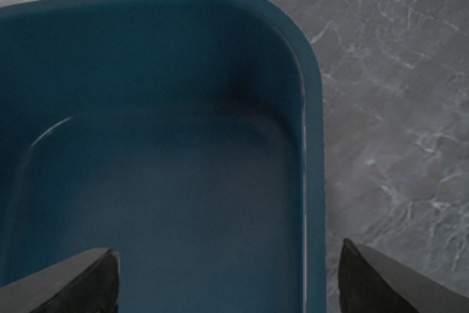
**For point (397, 222), what's the left/right correction for the gripper?**
6.7cm to the right.

**For point (188, 36), what's the left/right correction for the gripper?**
1.7cm to the left.

**How far does the TCP still need to travel forward to reach the level of point (188, 36)?**
Approx. 13.9cm.

**Give the straight-line distance between point (231, 26) and the tool tip.**
Approx. 13.2cm.

**Up or down in my own frame, to aim at point (188, 36)?**
Up.

**How far does the TCP still need to travel forward to reach the level of point (397, 222)?**
Approx. 11.0cm.

